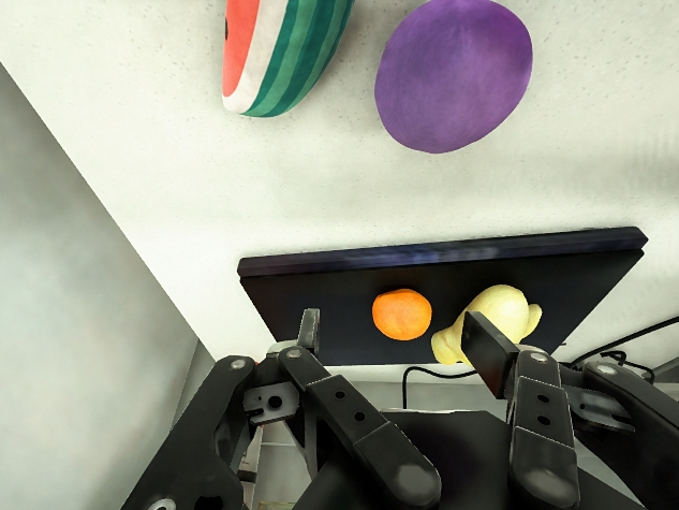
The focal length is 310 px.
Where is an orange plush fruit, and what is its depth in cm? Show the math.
Pixel: (407, 306)
Edge pixels: (372, 314), (431, 314)
Apparent span = 431 − 372 = 59 px
Real span ≈ 5.3 cm
Depth = focal length × real span / apparent span = 310 × 5.3 / 59 = 27.8 cm
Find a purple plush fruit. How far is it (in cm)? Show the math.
Pixel: (437, 62)
Edge pixels: (376, 76), (530, 76)
Apparent span = 530 − 376 = 154 px
Real span ≈ 6.4 cm
Depth = focal length × real span / apparent span = 310 × 6.4 / 154 = 12.9 cm
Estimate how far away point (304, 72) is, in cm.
14.8
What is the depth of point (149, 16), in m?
0.16
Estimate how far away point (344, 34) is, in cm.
16.7
